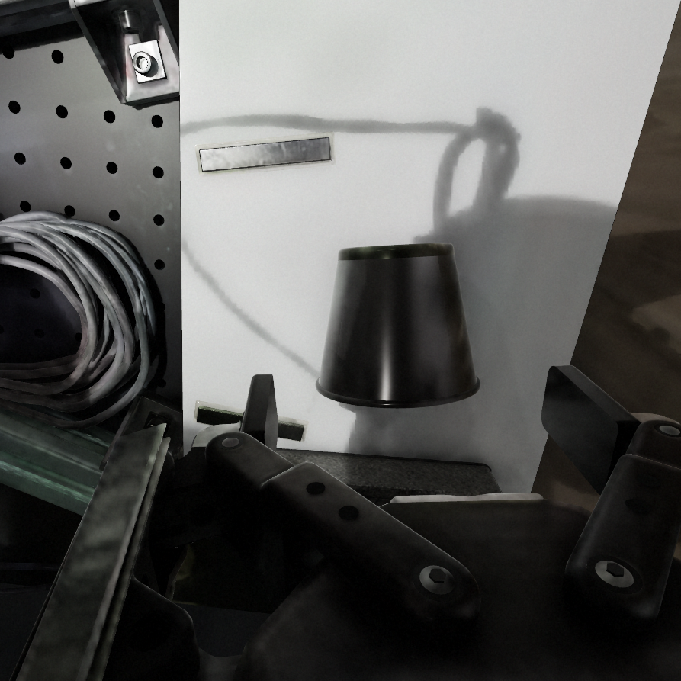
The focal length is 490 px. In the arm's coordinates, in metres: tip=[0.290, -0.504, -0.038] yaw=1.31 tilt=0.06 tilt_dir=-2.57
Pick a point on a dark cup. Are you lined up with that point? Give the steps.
Dark cup: pixel (383, 315)
Where the gripper would land: (397, 358)
Gap right in the image: about -0.005 m
Gap up in the image: about 0.015 m
Image right, in the arm's axes = (cos(yaw), sin(yaw)) = (cos(1.31), sin(1.31)) = (0.258, 0.966)
Image up, in the arm's axes = (-sin(yaw), cos(yaw)) = (-0.966, 0.258)
Move = gap right * image right + gap up * image up = -0.005 * (0.258, 0.966) + 0.015 * (-0.966, 0.258) = (-0.016, -0.001) m
New position = tip + move = (0.290, -0.504) + (-0.016, -0.001) = (0.274, -0.505) m
Length of the move = sqrt((-0.016)^2 + (-0.001)^2) = 0.016 m
Lined up (within 0.02 m)? 0.016 < 0.02, so yes
